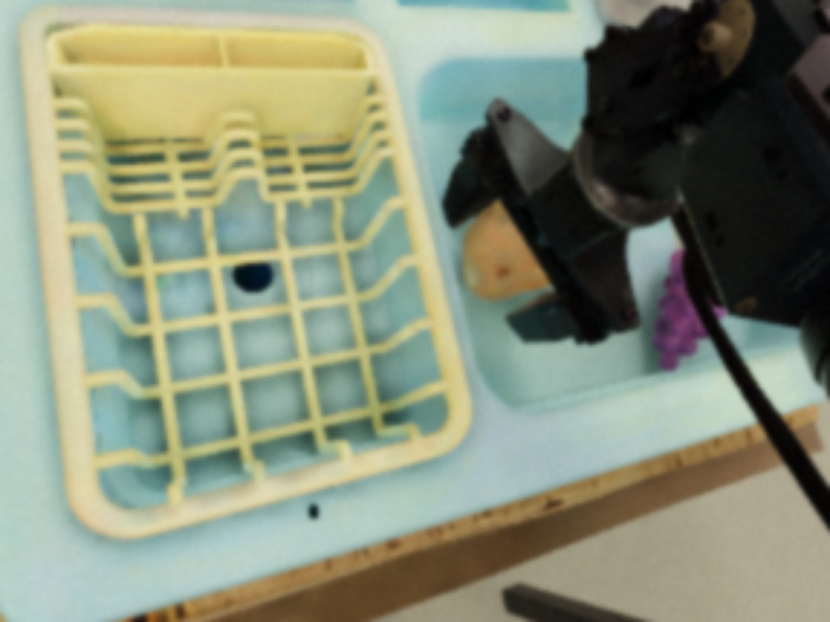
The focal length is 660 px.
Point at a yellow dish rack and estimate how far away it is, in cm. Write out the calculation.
Location: (111, 53)
Edge pixels: (219, 11), (274, 502)
Apparent span = sqrt((274 - 219)**2 + (502 - 11)**2) = 494 px
True span ~ 18.1 cm
Distance from the camera = focal length * true span / apparent span = 660 * 18.1 / 494 = 24.2 cm
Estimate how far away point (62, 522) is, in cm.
19.6
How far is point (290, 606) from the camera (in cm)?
29.6
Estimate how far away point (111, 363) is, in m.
0.242
